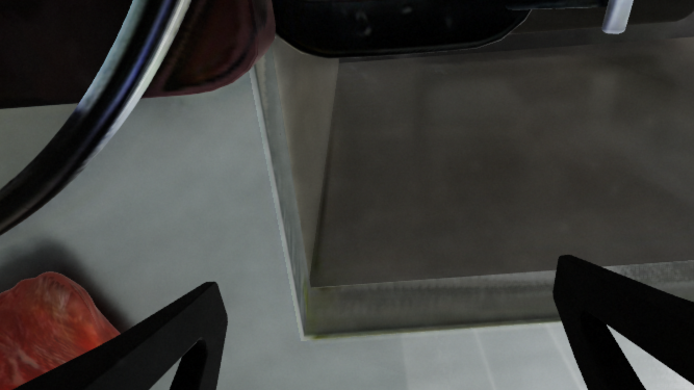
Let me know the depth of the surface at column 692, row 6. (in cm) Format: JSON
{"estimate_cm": 68.8}
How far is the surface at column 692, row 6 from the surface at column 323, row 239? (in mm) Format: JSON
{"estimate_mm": 786}
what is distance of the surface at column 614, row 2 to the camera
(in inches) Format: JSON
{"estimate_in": 7.1}
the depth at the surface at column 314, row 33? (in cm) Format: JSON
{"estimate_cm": 21.6}
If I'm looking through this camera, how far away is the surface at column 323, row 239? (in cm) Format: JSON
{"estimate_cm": 30.6}
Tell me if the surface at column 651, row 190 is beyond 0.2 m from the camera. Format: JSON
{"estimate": true}
